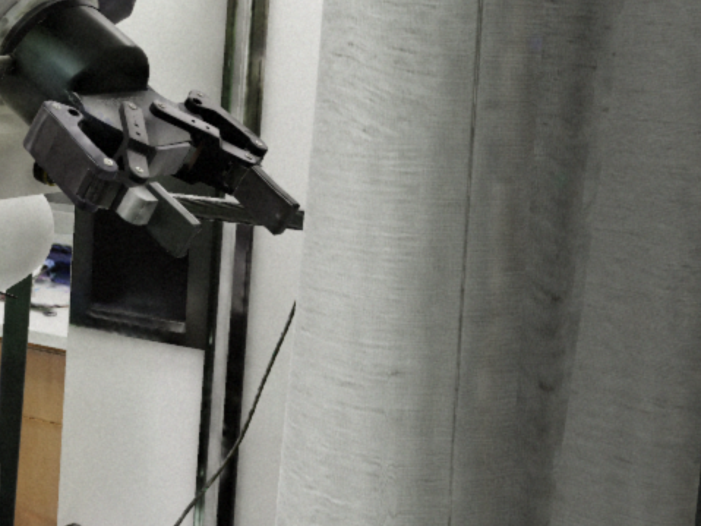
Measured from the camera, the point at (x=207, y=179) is 0.854 m away.
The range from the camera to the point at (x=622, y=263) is 1.129 m.
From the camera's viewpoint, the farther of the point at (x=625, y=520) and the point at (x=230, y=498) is the point at (x=230, y=498).
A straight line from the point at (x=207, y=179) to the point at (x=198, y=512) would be 1.871 m long.
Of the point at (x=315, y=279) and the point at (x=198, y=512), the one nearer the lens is the point at (x=315, y=279).
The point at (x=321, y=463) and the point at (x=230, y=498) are 1.923 m apart.
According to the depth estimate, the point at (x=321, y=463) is 0.735 m from the camera.
